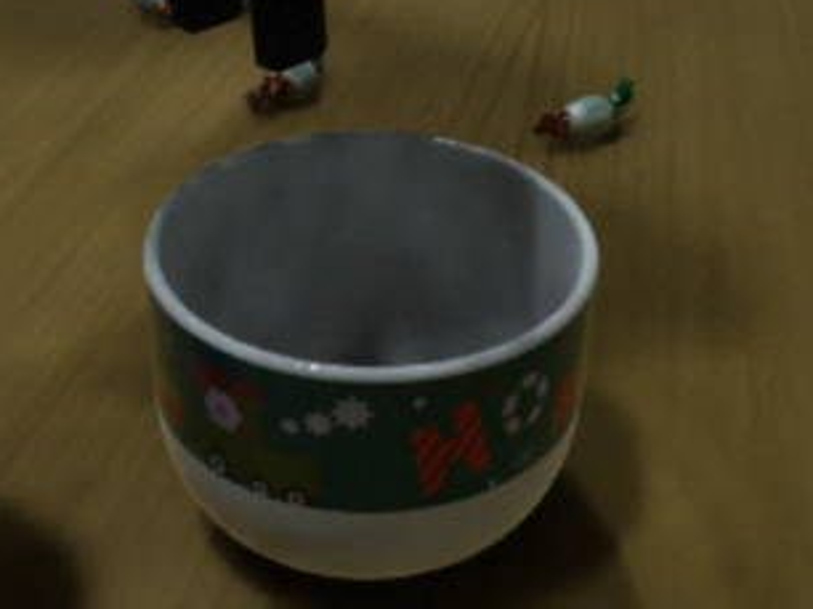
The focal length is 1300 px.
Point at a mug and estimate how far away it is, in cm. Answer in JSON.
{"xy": [365, 339], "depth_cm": 42.3}
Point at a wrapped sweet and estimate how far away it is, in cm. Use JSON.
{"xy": [588, 110], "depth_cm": 57.6}
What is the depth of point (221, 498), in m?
0.330
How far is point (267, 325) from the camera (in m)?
0.410
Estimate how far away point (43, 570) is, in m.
0.356
